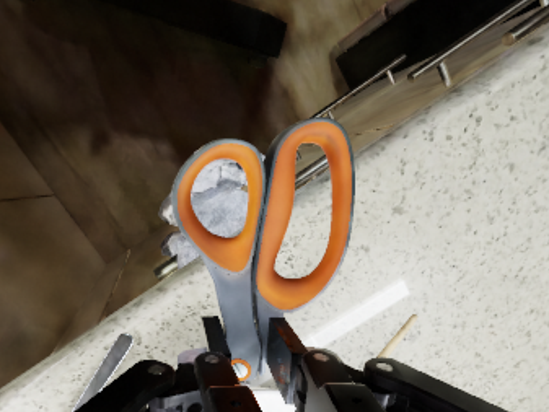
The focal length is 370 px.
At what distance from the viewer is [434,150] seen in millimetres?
301

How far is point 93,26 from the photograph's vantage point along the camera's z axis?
0.99 m

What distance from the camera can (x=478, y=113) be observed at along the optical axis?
1.013 feet

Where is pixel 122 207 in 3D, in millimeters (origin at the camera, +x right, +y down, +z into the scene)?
(-454, 13, 1028)

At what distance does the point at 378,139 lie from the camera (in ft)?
0.98

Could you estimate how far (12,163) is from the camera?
72.0 centimetres

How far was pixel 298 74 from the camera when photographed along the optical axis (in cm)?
117.1

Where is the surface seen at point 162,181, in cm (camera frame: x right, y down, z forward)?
(-34.3, -5.7, 106.1)

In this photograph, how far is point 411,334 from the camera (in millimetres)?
308

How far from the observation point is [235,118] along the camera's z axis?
44.11 inches

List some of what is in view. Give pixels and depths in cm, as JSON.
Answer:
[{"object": "orange handled scissors", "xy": [243, 298], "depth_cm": 15.5}]

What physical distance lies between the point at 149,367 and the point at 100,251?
3.393 ft
